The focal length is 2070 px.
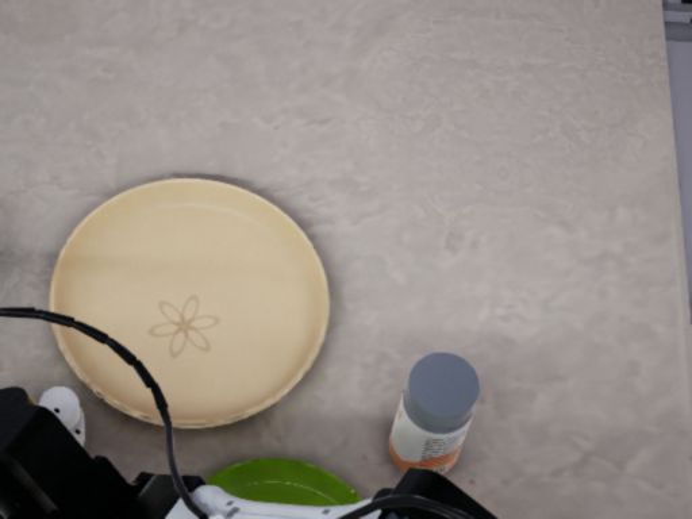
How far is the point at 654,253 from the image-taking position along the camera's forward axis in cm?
159.3

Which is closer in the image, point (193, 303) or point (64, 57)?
point (193, 303)

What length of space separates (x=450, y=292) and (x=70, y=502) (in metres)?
0.458

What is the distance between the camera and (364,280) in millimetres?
1555

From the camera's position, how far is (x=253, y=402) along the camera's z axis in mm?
1488

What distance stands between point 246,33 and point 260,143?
10.5 cm

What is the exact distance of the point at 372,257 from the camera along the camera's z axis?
156.6 centimetres

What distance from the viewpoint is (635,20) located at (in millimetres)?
1700

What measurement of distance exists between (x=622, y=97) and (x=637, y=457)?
315 millimetres

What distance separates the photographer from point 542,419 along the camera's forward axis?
151.3cm

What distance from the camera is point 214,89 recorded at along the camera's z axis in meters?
1.626

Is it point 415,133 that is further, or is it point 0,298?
point 415,133

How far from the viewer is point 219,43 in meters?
1.647

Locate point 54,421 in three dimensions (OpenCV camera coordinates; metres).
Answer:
(-0.165, 0.091, 1.172)

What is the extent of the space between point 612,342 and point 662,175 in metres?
0.158

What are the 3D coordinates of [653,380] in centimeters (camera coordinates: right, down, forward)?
(22.9, 9.0, 153.9)

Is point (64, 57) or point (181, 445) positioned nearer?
point (181, 445)
